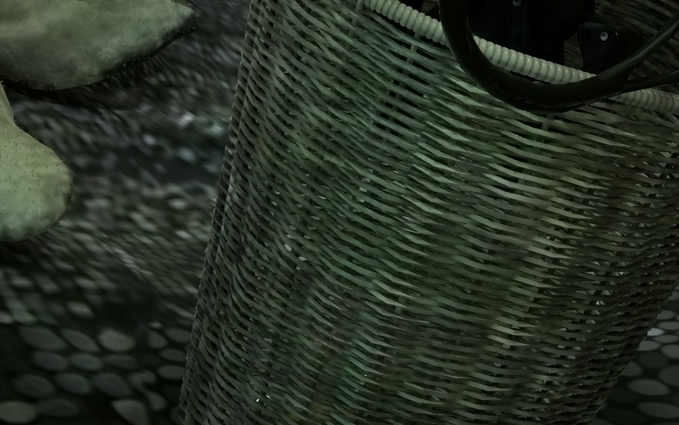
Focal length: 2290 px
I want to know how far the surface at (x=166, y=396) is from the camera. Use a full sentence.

The surface at (x=166, y=396) has a depth from the camera of 1.233 m.

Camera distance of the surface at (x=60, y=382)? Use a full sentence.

The depth of the surface at (x=60, y=382) is 1.202 m.

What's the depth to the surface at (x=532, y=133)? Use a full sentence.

Looking through the camera, the surface at (x=532, y=133) is about 1.001 m away.

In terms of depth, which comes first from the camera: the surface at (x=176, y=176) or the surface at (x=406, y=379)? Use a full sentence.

Measured from the camera, the closer of the surface at (x=176, y=176) and the surface at (x=406, y=379) is the surface at (x=406, y=379).

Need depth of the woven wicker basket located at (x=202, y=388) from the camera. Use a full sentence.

The camera depth at the woven wicker basket located at (x=202, y=388) is 1.147 m.

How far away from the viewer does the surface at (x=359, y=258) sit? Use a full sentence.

The camera depth at the surface at (x=359, y=258) is 1.043 m.

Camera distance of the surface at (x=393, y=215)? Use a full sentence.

The photo places the surface at (x=393, y=215) at a depth of 1.029 m.

